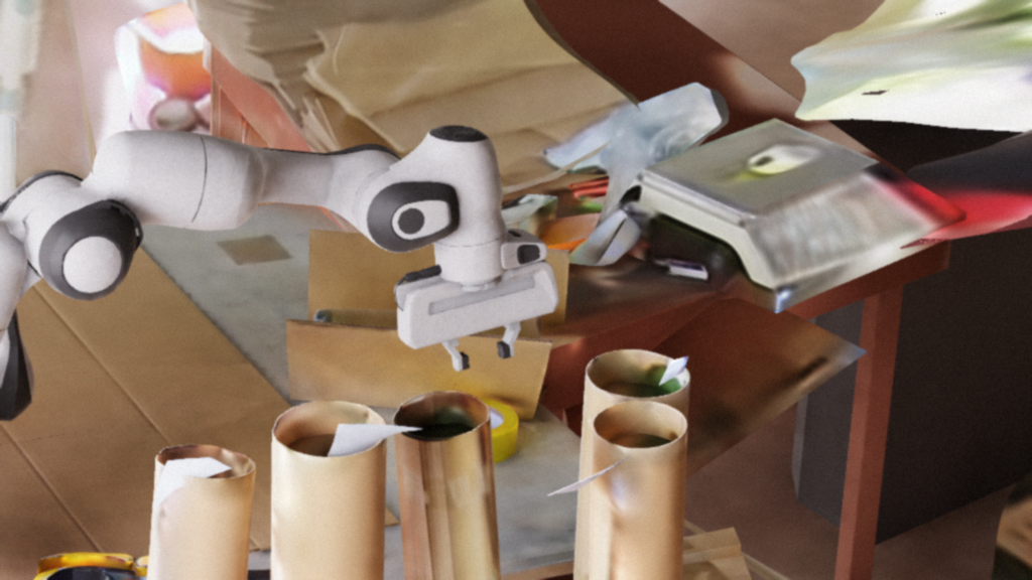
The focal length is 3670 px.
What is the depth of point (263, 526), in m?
4.804
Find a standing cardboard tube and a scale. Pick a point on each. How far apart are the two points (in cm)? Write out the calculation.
Standing cardboard tube: pixel (189, 548), depth ≈ 425.5 cm
Scale: pixel (794, 194), depth ≈ 544.5 cm
Gap in the image plane ≈ 90.5 cm
Depth gap = 544.5 − 425.5 = 119.0 cm
Distance = √(gap in the image plane² + depth gap²) = √(90.5² + 119.0²) = 149.5 cm
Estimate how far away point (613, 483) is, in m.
4.418
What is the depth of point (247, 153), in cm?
421.0
